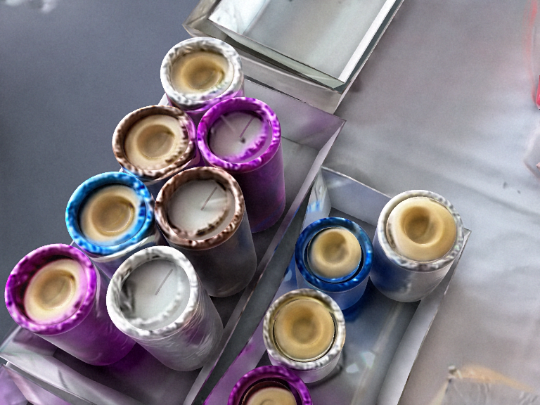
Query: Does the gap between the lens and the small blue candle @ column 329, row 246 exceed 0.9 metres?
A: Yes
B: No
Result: B
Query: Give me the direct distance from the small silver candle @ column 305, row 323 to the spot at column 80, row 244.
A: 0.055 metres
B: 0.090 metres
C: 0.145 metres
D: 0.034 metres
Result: C
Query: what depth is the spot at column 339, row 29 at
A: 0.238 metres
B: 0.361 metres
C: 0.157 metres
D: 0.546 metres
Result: D
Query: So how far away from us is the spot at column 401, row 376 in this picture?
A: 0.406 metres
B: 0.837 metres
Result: A
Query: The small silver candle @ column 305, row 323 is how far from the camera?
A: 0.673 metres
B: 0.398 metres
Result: B
